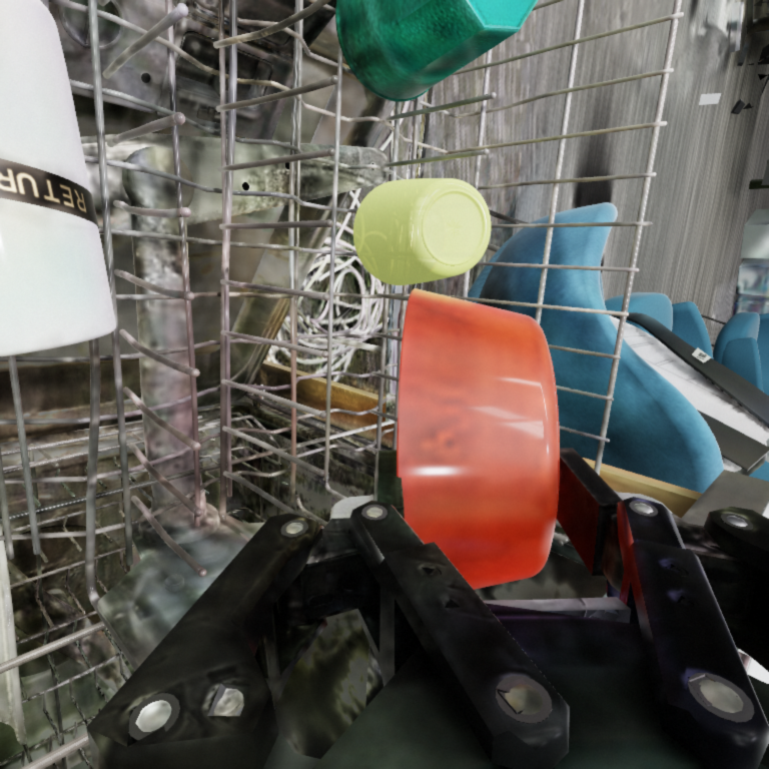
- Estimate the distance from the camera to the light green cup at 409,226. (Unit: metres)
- approx. 0.299 m
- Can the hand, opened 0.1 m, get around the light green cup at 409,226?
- yes
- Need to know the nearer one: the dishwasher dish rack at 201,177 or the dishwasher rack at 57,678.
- the dishwasher dish rack
